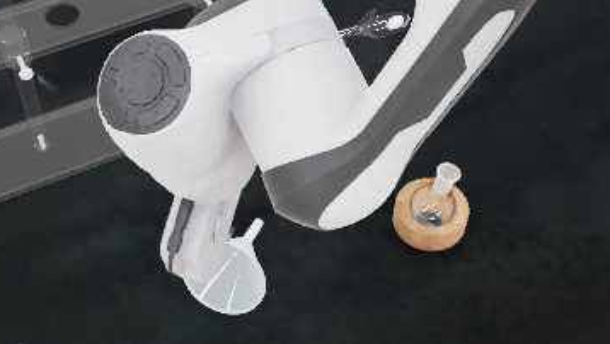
Tell me how far it is between the clear narrow-necked vessel at pixel column 392, row 16 and the round bottom flask at pixel column 423, row 206. Measure in inches.
Answer: 13.6
What's the depth of the round bottom flask at pixel column 423, row 206 in this frame (inches)?
Answer: 40.1
Guess how far the clear narrow-necked vessel at pixel column 392, row 16 is from the lens. Measure in inches.
Answer: 49.9
How far does the camera sit from pixel column 155, row 200 (inches)?
Answer: 42.2
Please tell me the depth of the clear rack at pixel column 23, row 40 as seen from the camera. Measure in inches.
Answer: 37.8
What's the depth of pixel column 379, row 281 in this frame (inches)?
Answer: 39.9
How far apart are pixel column 544, row 94 and pixel column 181, row 305 in real space, point to point (inches)?
Answer: 20.6
